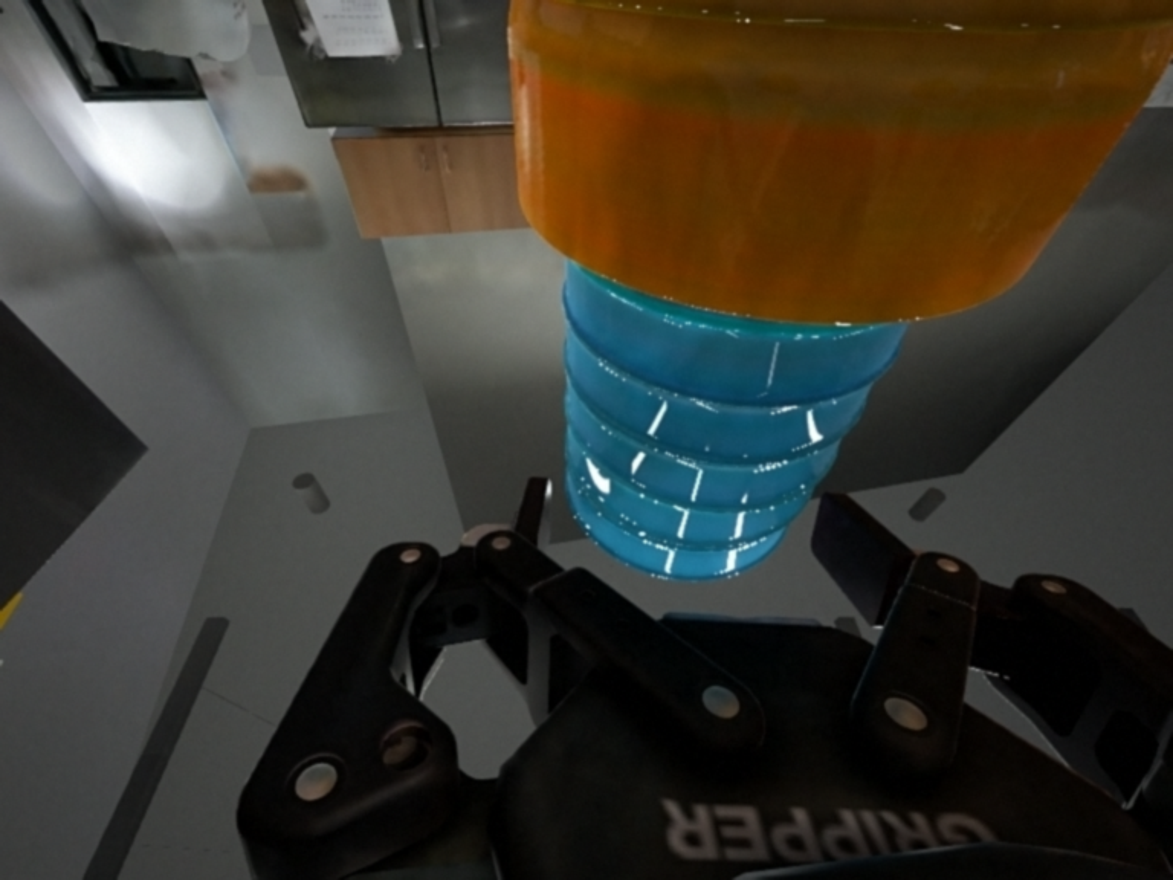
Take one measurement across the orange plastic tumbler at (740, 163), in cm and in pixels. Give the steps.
Actual span ≈ 6.8 cm
Edge pixels: (516, 155), (1091, 178)
Span in the image = √((1091 − 516)² + (178 − 155)²) = 575 px
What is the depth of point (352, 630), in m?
0.08
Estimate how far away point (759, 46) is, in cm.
4.3
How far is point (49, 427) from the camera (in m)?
0.72
